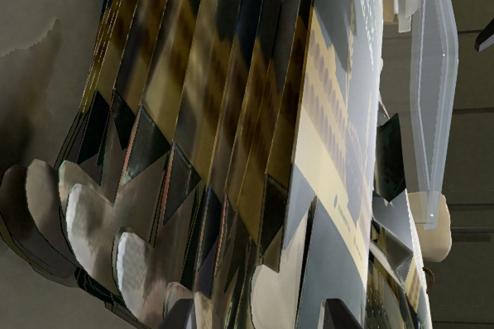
Prompt: what's the side-to-side gap from the fingers to the clear plastic container at pixel (x=448, y=26)
Use inches.
Response: Right: 5.9 in

Prompt: Pick whichever of the point at (x=281, y=180) and the point at (x=198, y=33) is closer to the fingertips.
Response: The point at (x=281, y=180)

Prompt: To get my fingers lined up with the point at (x=189, y=44), which way and how far do I move sideways (inches)?
Response: Left: 0.8 in

